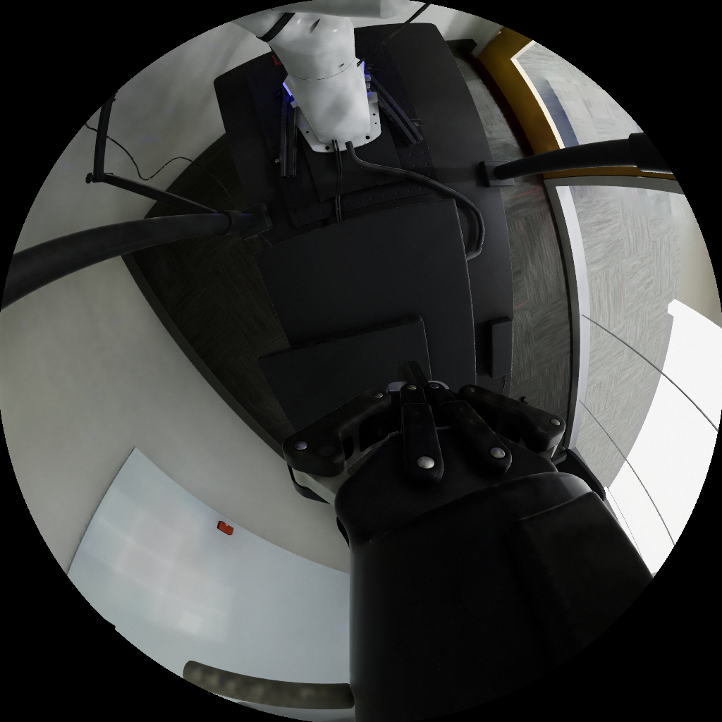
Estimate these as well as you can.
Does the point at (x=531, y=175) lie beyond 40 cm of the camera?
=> yes
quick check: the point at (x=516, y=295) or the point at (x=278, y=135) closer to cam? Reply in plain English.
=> The point at (x=278, y=135), by the look of it.
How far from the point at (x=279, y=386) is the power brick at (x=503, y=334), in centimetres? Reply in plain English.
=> About 53.2 cm, straight-line.
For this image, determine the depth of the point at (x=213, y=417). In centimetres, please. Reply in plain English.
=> 154.9 cm, roughly.
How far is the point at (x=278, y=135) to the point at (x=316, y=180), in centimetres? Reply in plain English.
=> roughly 13.9 cm
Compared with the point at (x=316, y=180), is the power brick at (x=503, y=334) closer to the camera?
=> no
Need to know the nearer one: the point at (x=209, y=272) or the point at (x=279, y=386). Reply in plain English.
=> The point at (x=279, y=386) is nearer.
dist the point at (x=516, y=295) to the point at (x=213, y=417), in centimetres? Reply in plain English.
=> My estimate is 223.6 cm.
